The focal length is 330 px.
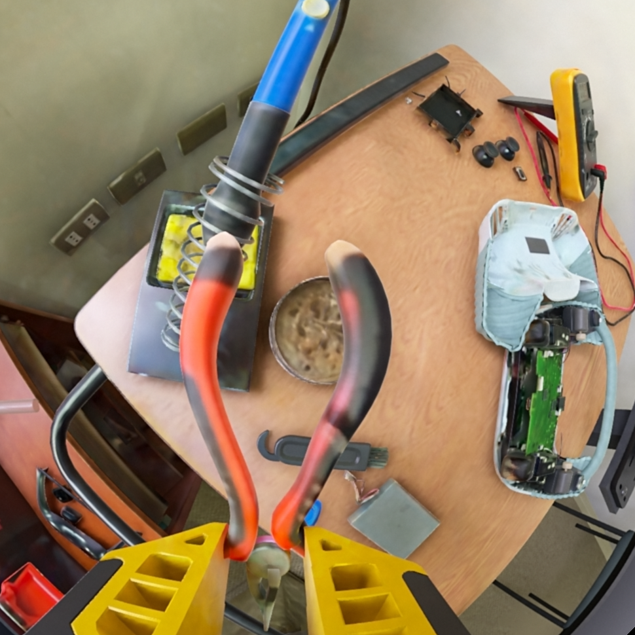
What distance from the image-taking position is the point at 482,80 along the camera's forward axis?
0.943 feet

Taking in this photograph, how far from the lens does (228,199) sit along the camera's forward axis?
0.109 metres

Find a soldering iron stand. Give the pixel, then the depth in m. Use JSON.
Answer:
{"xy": [160, 309], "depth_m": 0.170}

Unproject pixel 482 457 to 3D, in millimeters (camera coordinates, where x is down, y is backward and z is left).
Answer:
(109, -218, -131)

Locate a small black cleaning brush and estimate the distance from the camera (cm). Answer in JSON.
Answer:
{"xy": [297, 449], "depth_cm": 18.8}

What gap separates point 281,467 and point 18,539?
33.2cm

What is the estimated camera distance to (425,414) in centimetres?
21.3

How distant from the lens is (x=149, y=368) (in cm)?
16.5

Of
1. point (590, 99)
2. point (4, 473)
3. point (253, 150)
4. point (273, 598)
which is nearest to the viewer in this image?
point (273, 598)

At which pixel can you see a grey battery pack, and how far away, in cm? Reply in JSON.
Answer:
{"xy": [400, 516], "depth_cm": 19.1}

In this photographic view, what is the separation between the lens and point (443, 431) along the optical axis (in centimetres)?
21.4

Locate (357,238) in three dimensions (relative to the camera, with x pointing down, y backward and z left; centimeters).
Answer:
(-5.4, -21.9, -2.8)

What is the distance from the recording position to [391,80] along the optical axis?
0.237 m

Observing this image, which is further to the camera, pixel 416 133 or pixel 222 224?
pixel 416 133

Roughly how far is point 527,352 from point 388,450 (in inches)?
5.21

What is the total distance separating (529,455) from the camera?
19.1 centimetres

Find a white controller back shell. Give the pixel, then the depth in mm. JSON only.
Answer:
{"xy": [526, 233], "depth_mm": 237}

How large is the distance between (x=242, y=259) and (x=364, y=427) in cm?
15.5

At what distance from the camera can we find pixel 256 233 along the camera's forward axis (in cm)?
18.6

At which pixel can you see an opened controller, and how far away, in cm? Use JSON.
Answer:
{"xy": [522, 396], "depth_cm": 21.4}

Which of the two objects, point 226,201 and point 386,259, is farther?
point 386,259

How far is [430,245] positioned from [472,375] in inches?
4.00
